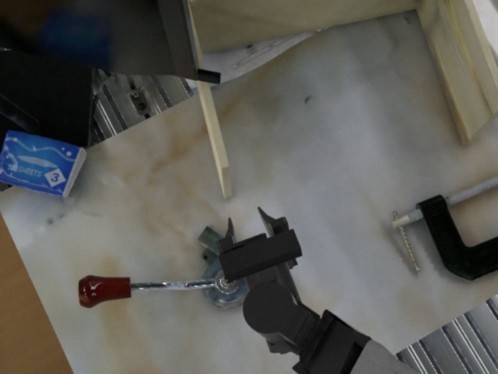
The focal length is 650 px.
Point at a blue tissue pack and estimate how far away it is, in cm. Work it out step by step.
Position in the image: (37, 169)
Edge pixels: (34, 191), (47, 137)
Size in the image = √((47 − 34)² + (191 − 137)²) = 56 px
Real size ≈ 8.3 cm
Depth = focal length × real size ÷ size in the image = 650 × 8.3 ÷ 56 = 96.3 cm
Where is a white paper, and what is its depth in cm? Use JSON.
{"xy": [262, 54], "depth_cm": 107.6}
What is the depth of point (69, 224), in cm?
99.9
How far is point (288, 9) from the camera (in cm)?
99.9
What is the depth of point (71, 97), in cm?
103.7
